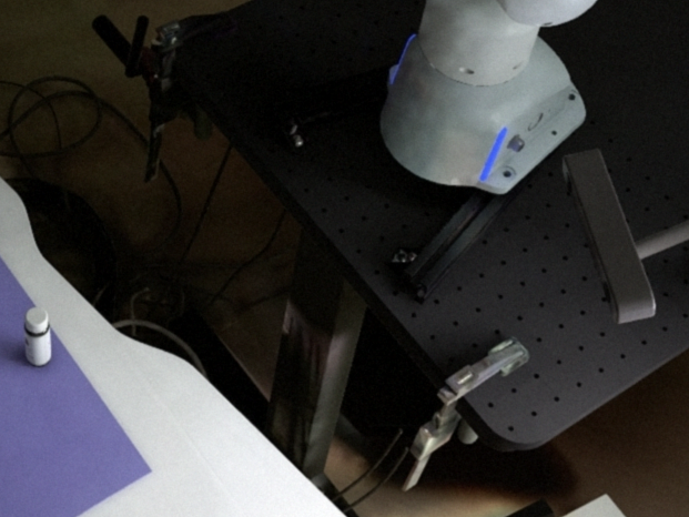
Q: How far is the spot at (427, 393) away from the spot at (679, 6)? Use feet.
A: Approximately 2.5 ft
Q: So how far away from us is the spot at (333, 183) in this picture? Use feet.
A: Approximately 5.5 ft
Q: Which has more distance from the camera: the spot at (108, 36) or the spot at (565, 298)?
A: The spot at (108, 36)
Q: Does the spot at (451, 229) fall at a range of less than 2 ft from the camera? Reply YES or NO.
A: NO
Q: Along the viewing direction, how far away is the spot at (679, 6)? Use feet.
A: Approximately 6.2 ft
